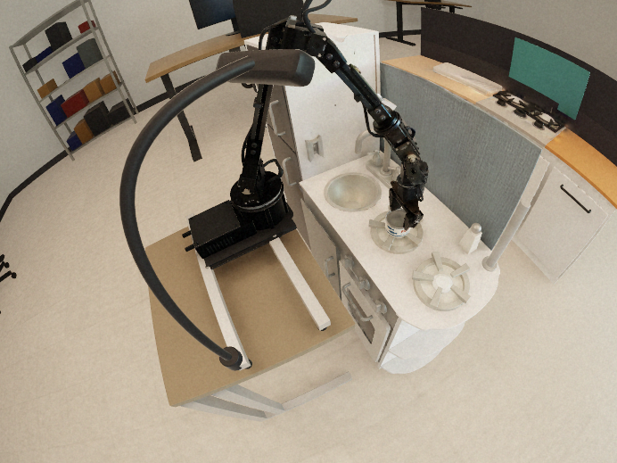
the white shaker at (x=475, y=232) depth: 54.6 centimeters
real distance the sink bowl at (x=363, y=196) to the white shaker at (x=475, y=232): 36.0 centimeters
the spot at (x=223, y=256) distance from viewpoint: 50.5 centimeters
